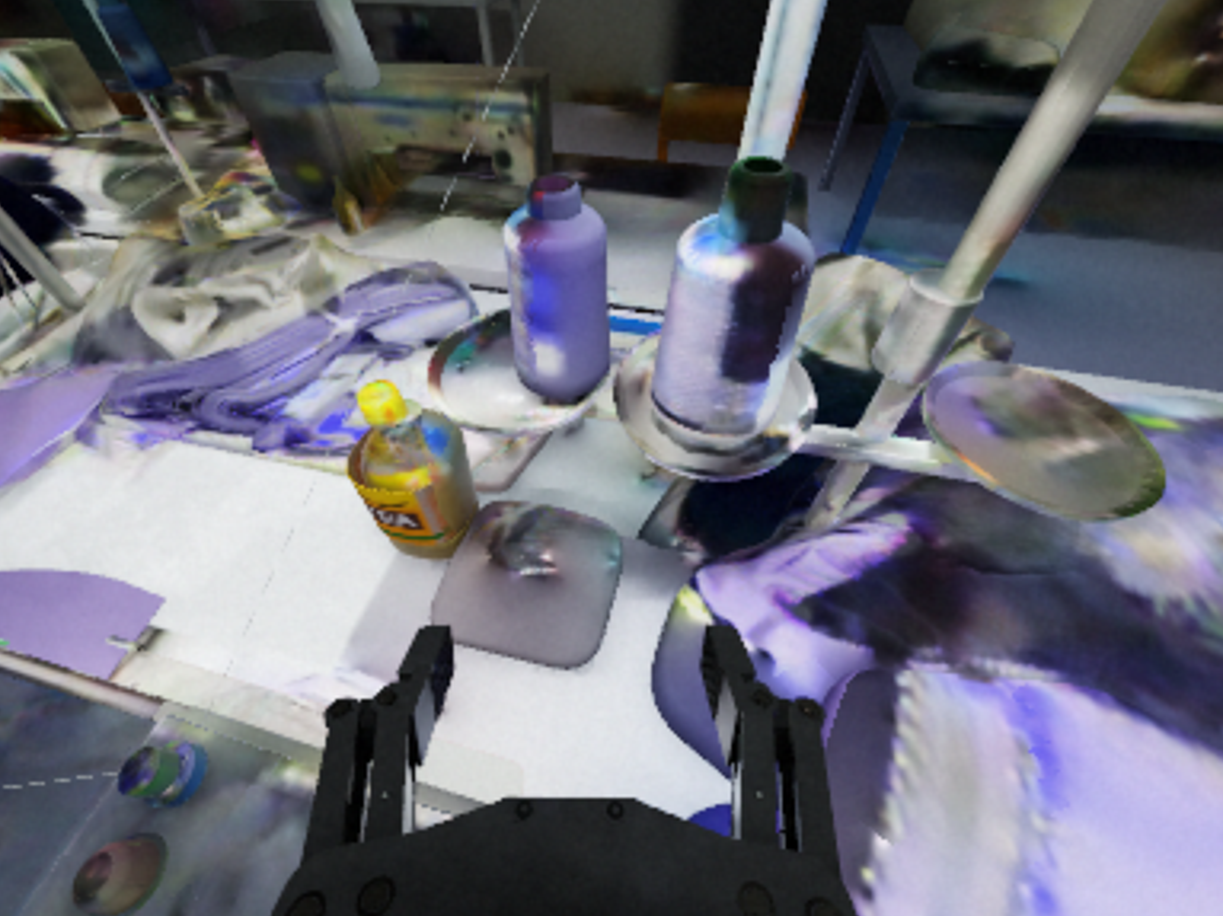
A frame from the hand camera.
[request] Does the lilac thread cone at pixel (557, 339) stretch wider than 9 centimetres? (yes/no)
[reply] no
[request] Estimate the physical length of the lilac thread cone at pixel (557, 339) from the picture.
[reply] 12.0 centimetres
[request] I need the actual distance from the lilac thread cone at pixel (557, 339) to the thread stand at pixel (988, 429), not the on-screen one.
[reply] 26.7 centimetres
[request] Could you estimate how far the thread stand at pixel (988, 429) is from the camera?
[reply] 31.1 centimetres
